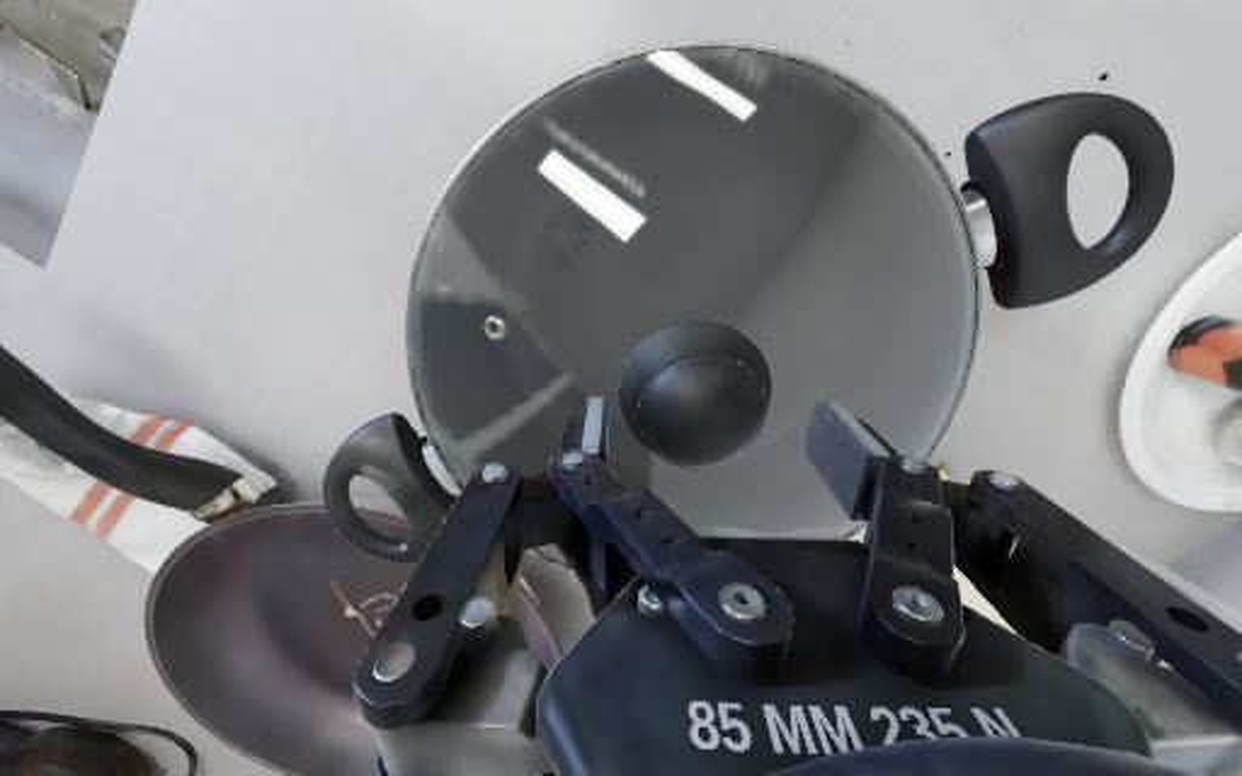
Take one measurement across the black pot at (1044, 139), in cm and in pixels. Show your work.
Actual size ~ 7.8 cm
Edge pixels: (1039, 97), (1101, 280)
Apparent size = sqrt((1101 - 1039)**2 + (280 - 97)**2) = 193 px
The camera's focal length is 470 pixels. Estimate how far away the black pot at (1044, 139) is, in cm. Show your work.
Depth = focal length * actual size / apparent size = 470 * 7.8 / 193 = 19.0 cm
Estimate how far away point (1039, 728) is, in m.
0.063
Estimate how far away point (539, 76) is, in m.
0.263
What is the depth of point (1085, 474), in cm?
35.6
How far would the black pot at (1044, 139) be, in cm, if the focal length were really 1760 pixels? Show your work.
Depth = focal length * actual size / apparent size = 1760 * 7.8 / 193 = 71.1 cm
